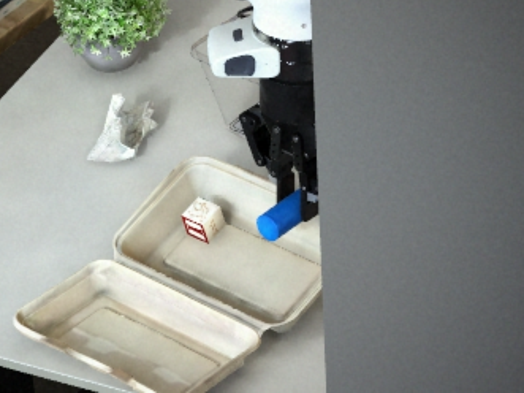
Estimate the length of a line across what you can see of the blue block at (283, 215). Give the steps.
Real size ~ 4.9 cm
Opposite edges: (260, 232), (300, 205)
Apparent size = sqrt((300 - 260)**2 + (232 - 205)**2) = 48 px
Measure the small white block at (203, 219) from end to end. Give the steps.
Real size ~ 4.1 cm
Opposite edges: (189, 207), (218, 233)
Apparent size = sqrt((218 - 189)**2 + (233 - 207)**2) = 39 px
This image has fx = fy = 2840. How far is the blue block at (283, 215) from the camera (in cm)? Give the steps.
Distance from the camera = focal length * real size / apparent size = 2840 * 4.9 / 48 = 289.9 cm
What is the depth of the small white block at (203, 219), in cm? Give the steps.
Distance from the camera = focal length * real size / apparent size = 2840 * 4.1 / 39 = 298.6 cm
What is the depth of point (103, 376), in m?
2.830
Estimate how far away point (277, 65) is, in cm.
274.9
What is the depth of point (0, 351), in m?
2.875
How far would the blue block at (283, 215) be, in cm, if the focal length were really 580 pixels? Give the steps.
Distance from the camera = focal length * real size / apparent size = 580 * 4.9 / 48 = 59.2 cm
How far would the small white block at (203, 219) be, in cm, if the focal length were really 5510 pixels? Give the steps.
Distance from the camera = focal length * real size / apparent size = 5510 * 4.1 / 39 = 579.3 cm
